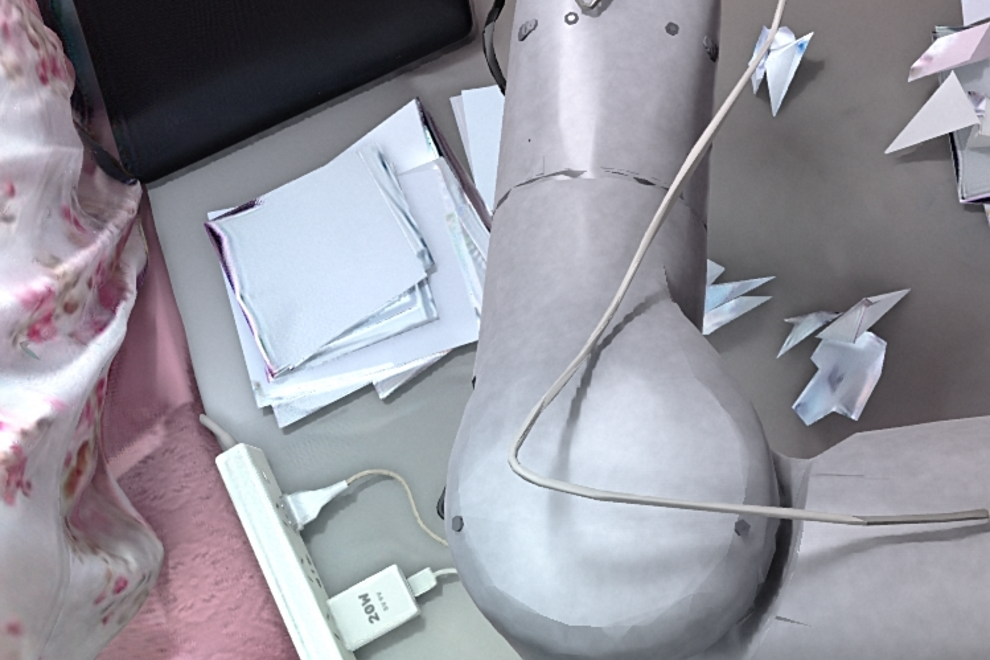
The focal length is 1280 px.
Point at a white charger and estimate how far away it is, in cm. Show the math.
Location: (378, 594)
Edges: (359, 582), (385, 632)
Size in the image = √((385 − 359)² + (632 − 582)²) = 56 px
True size ≈ 3.6 cm
Depth = focal length × true size / size in the image = 1280 × 3.6 / 56 = 82.3 cm
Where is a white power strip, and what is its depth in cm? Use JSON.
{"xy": [274, 531], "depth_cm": 85.5}
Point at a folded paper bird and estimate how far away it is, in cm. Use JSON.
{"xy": [847, 376], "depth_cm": 90.1}
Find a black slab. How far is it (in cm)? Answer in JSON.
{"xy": [189, 4], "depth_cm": 103.4}
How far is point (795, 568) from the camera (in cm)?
35.9
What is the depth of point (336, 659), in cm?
82.2
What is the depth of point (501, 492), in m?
0.377
